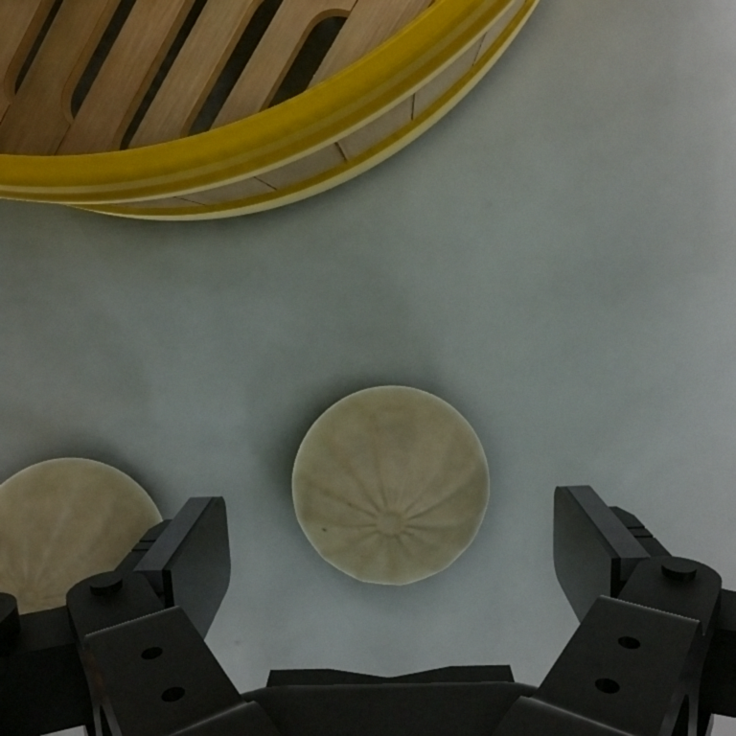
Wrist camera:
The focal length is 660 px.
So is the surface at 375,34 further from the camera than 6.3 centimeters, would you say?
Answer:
Yep.
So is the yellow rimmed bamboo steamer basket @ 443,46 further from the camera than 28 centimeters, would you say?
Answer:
Nope.
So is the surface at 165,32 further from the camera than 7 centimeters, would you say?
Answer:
Yep.
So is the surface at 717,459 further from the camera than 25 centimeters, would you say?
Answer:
Nope.
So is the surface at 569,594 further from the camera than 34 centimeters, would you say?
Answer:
Nope.
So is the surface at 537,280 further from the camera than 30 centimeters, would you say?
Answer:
Nope.
